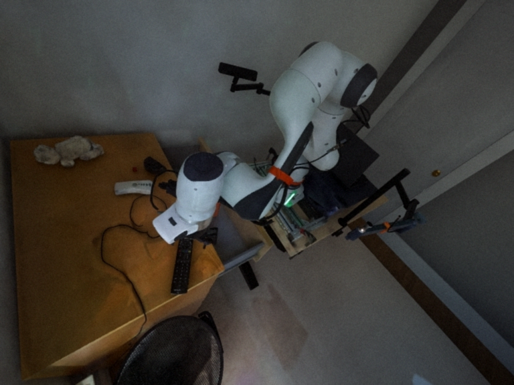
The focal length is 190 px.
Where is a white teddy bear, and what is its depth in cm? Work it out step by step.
Location: (79, 145)
Edge pixels: (65, 139), (72, 166)
Size in pixels = sqrt((72 - 65)^2 + (166 - 139)^2) = 28 px
Actual size ≈ 9.9 cm
Depth = focal length * actual size / size in pixels = 190 * 9.9 / 28 = 67.2 cm
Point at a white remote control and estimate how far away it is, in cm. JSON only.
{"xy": [142, 184], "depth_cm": 76.7}
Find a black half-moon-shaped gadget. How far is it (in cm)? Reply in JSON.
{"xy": [149, 165], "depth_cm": 83.2}
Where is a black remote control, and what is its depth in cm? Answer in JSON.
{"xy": [181, 278], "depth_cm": 61.0}
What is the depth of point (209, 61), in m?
0.958
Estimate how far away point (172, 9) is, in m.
0.745
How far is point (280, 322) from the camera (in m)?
1.355
